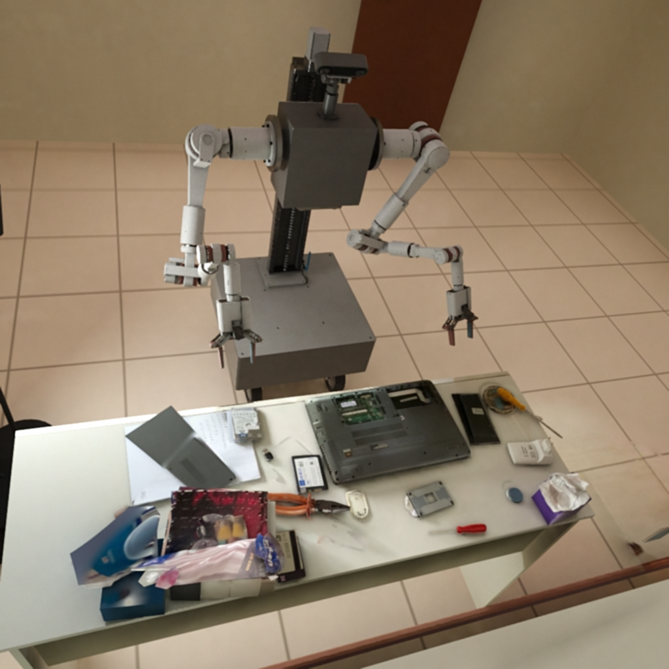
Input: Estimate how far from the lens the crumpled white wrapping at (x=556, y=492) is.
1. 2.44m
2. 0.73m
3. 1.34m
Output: 3
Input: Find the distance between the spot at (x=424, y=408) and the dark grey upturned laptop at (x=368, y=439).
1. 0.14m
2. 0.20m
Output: 2
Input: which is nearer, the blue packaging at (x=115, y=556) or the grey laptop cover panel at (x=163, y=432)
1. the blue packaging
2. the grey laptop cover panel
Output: 1
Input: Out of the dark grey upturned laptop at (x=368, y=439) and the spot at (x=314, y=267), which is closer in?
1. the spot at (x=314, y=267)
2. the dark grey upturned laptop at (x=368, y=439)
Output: 2
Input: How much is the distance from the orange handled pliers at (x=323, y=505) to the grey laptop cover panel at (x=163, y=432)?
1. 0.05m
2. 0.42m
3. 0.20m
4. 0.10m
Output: 2
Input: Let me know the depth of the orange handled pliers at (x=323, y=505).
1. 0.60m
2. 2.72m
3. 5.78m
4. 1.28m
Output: 4
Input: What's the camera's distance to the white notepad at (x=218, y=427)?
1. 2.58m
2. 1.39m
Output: 2
